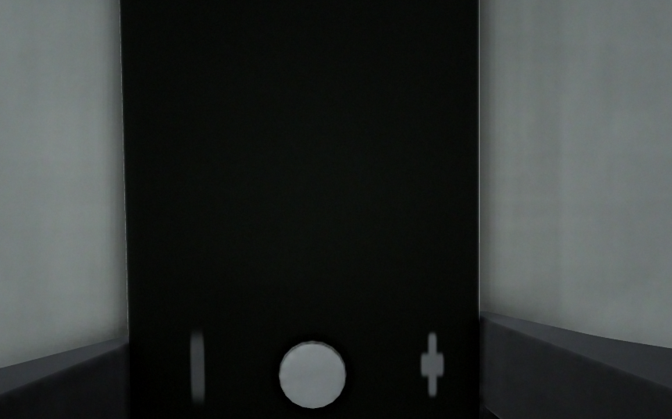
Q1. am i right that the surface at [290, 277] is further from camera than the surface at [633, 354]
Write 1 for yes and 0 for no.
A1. 1

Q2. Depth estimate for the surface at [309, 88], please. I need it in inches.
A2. Around 4.0 inches

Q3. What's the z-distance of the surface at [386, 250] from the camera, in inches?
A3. Around 4.1 inches

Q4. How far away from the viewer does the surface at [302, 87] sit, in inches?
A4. Around 4.0 inches

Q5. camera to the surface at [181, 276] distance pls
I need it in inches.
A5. Around 4.1 inches

